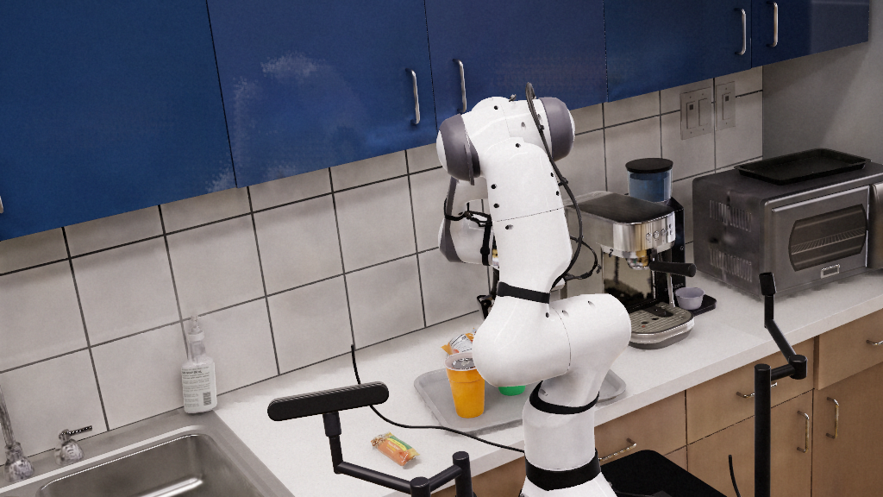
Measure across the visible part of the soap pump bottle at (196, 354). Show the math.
Real size ≈ 22.5 cm
Endpoints: (194, 313), (200, 412)
Apparent size = √((200 - 194)² + (412 - 313)²) = 99 px
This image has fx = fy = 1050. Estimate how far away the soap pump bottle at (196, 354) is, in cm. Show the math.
Depth = focal length · real size / apparent size = 1050 · 22.5 / 99 = 238.6 cm
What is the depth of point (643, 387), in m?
2.24
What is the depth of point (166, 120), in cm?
182.8
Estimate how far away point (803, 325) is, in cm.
246.3
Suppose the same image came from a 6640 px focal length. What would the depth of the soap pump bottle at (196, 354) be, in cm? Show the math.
Depth = focal length · real size / apparent size = 6640 · 22.5 / 99 = 1509.1 cm
